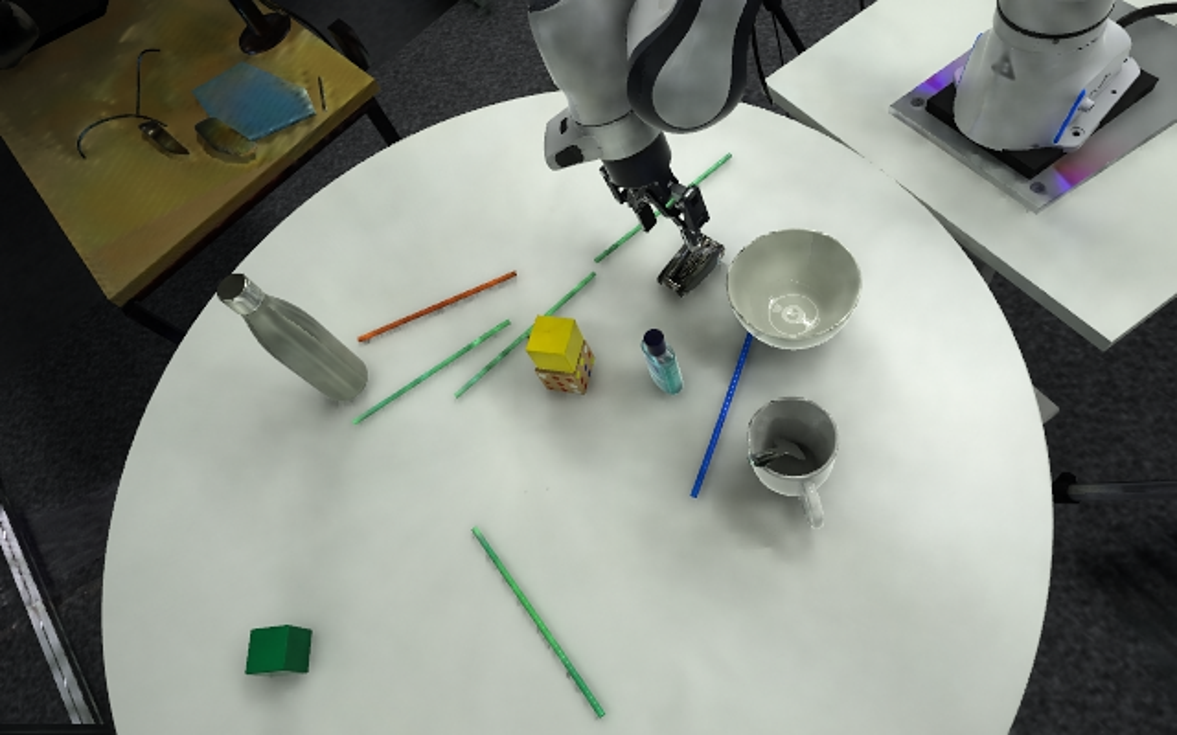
Q1. Quick check: width of the green cube located at column 293, row 655 in metres? No need to be exact.
A1. 0.07 m

Q2. Quick check: width of the white bowl located at column 819, row 291 in metres? No need to be exact.
A2. 0.15 m

Q3. Quick check: width of the yellow cube located at column 558, row 337 in metres? No need to be exact.
A3. 0.07 m

Q4. Quick check: width of the silver metal bottle located at column 315, row 368 in metres? No need to be exact.
A4. 0.07 m

Q5. distance the white bowl located at column 819, row 291 and the silver metal bottle located at column 315, row 368
(Unit: metres) No need to be exact.
A5. 0.64 m

